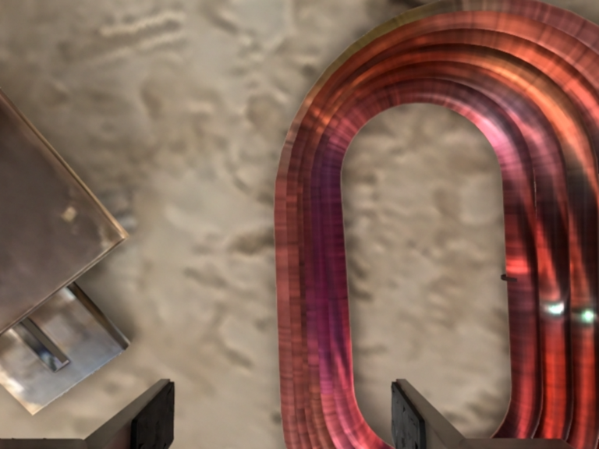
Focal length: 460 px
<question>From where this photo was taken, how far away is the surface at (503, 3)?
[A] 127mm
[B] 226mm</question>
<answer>[B] 226mm</answer>
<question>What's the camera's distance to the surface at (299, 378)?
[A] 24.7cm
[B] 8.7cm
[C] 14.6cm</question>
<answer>[A] 24.7cm</answer>
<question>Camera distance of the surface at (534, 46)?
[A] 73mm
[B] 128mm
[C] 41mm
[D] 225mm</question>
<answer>[D] 225mm</answer>
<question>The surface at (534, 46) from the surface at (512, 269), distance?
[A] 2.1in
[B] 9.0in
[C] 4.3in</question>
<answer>[C] 4.3in</answer>
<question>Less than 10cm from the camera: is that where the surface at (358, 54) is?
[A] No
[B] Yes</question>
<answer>[A] No</answer>
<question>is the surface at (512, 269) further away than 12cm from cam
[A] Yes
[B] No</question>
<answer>[A] Yes</answer>
